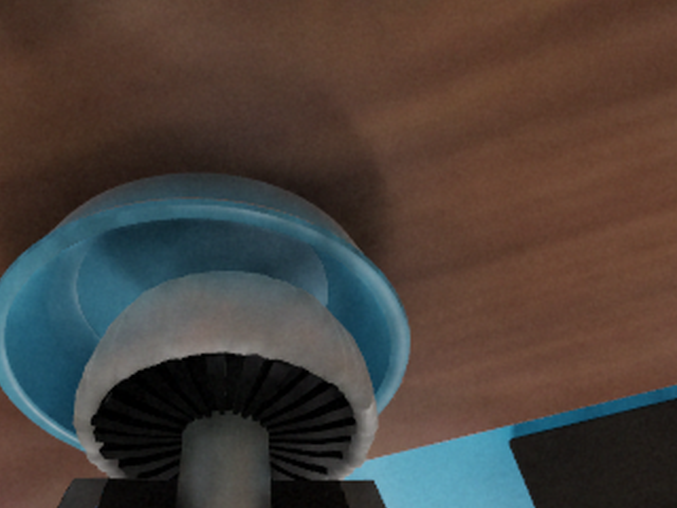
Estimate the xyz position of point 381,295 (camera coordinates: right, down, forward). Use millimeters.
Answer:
(6, 6, 92)

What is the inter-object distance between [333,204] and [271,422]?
3.8 centimetres

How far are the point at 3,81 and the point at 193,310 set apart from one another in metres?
0.05

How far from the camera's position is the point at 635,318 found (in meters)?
0.14

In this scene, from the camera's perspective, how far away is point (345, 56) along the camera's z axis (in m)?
0.08

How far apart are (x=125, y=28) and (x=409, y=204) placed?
0.189 ft

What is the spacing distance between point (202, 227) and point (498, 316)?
67 millimetres

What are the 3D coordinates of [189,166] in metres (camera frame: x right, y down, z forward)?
(-0.026, -0.015, 0.092)

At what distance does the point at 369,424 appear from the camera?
88 millimetres

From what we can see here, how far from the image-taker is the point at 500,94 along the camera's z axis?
91 millimetres

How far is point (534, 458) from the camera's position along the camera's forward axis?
23.7 cm

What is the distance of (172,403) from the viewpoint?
0.08 m

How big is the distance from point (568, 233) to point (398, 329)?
4.0 cm

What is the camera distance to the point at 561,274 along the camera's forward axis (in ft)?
0.40

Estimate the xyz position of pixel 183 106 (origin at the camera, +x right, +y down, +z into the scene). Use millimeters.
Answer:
(-25, -23, 84)

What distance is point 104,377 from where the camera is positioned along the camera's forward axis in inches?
2.94

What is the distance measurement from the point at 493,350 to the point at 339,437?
2.24 inches

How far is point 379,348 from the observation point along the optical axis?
0.354 feet
